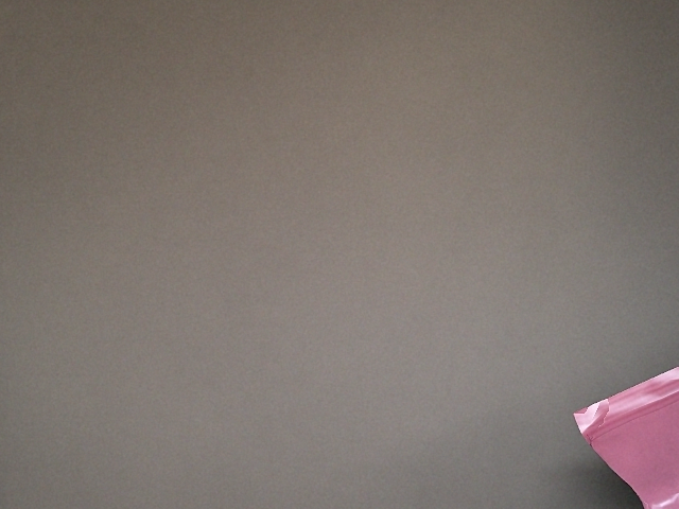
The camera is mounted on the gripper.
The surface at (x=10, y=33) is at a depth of 0.30 m.
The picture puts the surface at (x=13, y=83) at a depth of 0.29 m.
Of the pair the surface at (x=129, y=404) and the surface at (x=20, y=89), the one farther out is the surface at (x=20, y=89).
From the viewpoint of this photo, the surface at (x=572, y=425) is 0.21 m away.
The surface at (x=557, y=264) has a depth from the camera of 0.22 m.
